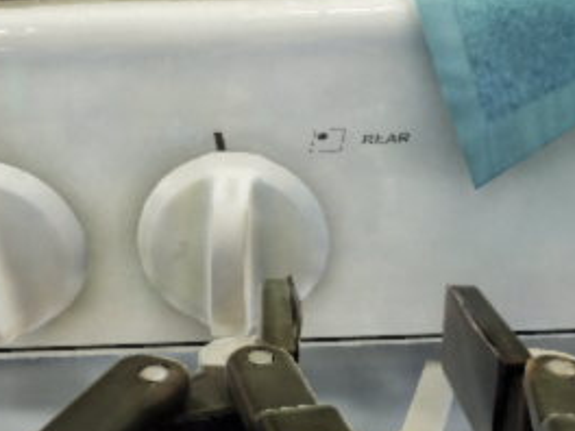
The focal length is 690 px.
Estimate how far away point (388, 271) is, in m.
0.23
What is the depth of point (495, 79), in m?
0.20
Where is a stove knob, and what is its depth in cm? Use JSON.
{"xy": [236, 236], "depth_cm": 19.2}
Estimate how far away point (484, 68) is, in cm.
20.1
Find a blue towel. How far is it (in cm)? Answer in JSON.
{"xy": [523, 48], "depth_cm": 19.9}
